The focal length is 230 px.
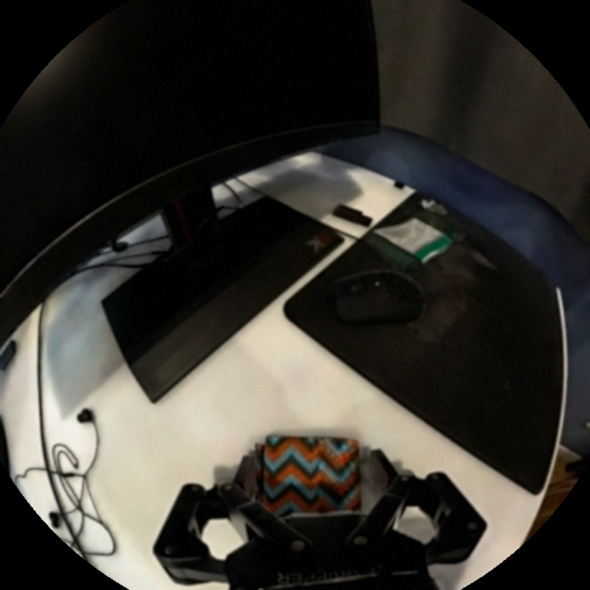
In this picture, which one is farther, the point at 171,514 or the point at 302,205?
the point at 302,205

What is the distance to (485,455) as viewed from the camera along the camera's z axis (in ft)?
0.440

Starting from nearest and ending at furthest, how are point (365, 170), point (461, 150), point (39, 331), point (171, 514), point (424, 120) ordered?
point (171, 514) < point (39, 331) < point (461, 150) < point (424, 120) < point (365, 170)

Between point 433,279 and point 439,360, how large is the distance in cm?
11.9

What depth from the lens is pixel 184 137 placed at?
0.120 m

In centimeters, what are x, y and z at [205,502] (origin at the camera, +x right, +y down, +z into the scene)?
(-4.8, 11.1, 8.3)

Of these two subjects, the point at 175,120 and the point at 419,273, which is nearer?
the point at 175,120

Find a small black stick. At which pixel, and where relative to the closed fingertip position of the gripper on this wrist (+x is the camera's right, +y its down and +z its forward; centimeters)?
(342, 210), offset (6.0, -26.0, 19.5)

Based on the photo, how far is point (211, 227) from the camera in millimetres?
264

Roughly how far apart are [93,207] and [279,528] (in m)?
0.193

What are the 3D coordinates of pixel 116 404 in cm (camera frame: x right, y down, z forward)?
(-18.2, 11.2, 17.0)

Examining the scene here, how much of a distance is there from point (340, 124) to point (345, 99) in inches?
1.47

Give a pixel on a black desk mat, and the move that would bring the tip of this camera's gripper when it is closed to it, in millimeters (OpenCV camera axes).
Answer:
(479, 306), offset (236, -111, 97)

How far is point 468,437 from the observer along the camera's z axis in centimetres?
15.0

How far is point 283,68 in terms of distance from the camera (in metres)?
0.135

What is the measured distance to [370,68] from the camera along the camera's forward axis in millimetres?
201

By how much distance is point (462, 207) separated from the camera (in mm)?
427

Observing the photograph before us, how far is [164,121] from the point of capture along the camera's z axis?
10.3 cm

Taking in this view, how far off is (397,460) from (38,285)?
29.4 centimetres

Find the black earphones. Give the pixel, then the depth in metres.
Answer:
[81, 416], 0.144 metres
